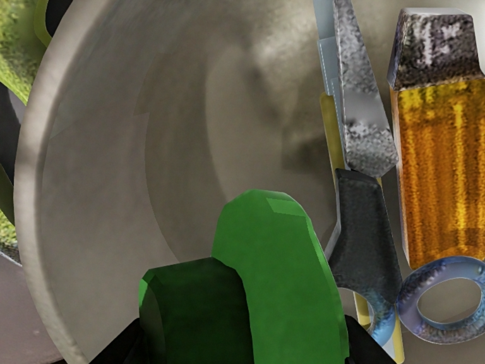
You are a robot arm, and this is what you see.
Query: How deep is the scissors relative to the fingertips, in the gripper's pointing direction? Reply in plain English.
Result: 4 centimeters in the pointing direction.
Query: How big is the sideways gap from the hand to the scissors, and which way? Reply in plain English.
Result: About 3 centimeters to the right, I think.
